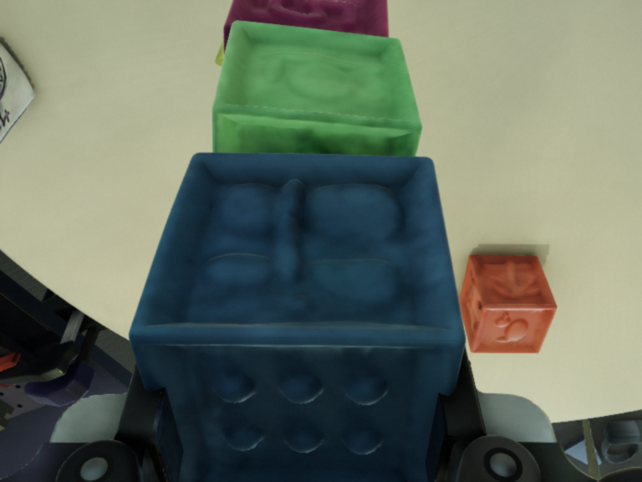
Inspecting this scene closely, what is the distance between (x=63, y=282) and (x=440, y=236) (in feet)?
1.487

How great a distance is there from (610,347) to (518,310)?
16.8 cm

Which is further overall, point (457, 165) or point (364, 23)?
point (457, 165)

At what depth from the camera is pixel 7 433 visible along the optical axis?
72.1 cm

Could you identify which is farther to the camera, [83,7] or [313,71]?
[83,7]

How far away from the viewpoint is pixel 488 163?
0.425m

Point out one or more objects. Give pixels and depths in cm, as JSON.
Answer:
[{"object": "orange-red cube", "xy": [496, 296], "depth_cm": 45.3}, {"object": "blue cube", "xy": [292, 279], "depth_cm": 11.1}]

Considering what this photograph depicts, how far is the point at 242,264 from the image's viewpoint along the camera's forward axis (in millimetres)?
113

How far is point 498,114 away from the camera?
39.9 centimetres

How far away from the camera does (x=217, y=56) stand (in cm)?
26.2

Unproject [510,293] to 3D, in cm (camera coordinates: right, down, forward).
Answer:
(14.1, 3.9, 45.5)

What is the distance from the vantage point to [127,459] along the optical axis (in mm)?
95

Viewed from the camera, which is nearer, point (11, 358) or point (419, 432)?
point (419, 432)

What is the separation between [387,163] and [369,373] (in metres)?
0.049

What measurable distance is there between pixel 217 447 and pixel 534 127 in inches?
13.58

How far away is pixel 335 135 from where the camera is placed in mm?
164

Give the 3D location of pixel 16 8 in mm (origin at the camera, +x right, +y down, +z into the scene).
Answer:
(-177, -135, 354)

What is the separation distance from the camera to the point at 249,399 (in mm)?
115
